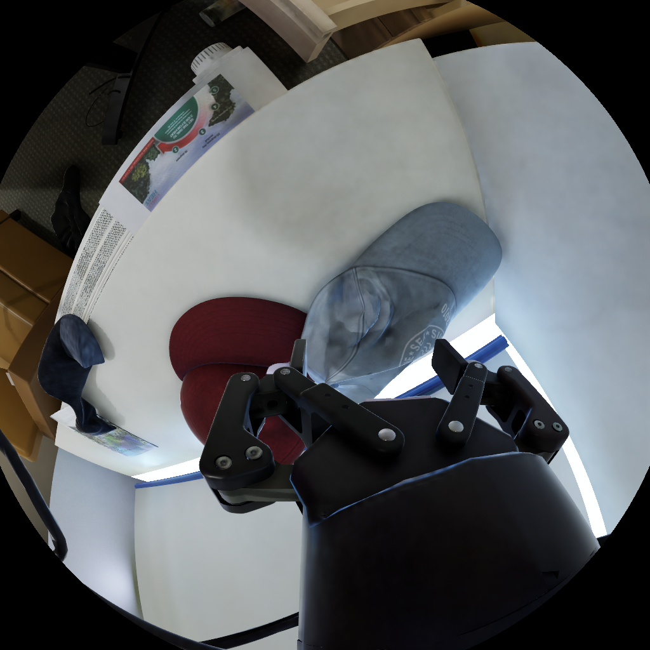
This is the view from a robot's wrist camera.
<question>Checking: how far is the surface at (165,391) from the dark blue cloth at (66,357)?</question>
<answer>0.153 m</answer>
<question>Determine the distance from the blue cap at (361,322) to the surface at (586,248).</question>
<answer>0.182 m</answer>
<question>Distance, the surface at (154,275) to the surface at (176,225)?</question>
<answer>0.054 m</answer>
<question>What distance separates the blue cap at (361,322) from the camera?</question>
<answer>0.189 m</answer>
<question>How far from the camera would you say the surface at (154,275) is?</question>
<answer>0.175 m</answer>
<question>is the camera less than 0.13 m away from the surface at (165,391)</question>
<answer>no</answer>
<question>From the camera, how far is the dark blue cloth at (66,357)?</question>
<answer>0.167 m</answer>
